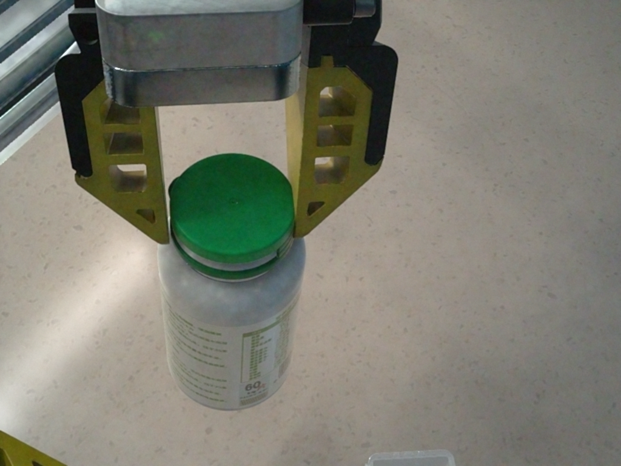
- Who's farther from the camera here, the spot at x=566, y=148 or the white pill bottle at x=251, y=313? Answer in a sentence.
- The spot at x=566, y=148 lies farther out.
- The spot at x=572, y=255 and the white pill bottle at x=251, y=313: distance in cm? Answer in a sentence.
- I'd say 27.2 cm.
- The spot at x=131, y=459 to the spot at x=557, y=195, how far in cm? Tell me briefly.
- Around 28.2 cm, point to point.
